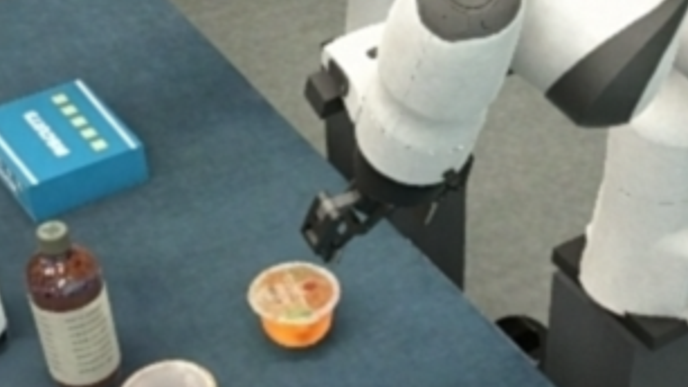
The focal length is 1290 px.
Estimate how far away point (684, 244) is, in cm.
128.7
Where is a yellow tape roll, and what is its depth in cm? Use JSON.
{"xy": [147, 385], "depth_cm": 120.5}
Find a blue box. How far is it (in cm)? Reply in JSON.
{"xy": [73, 142], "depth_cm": 145.6}
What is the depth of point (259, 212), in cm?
145.9
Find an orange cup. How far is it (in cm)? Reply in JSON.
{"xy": [304, 316], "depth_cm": 125.7}
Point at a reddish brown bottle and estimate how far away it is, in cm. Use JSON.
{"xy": [79, 302], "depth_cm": 116.5}
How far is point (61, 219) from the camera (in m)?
1.436
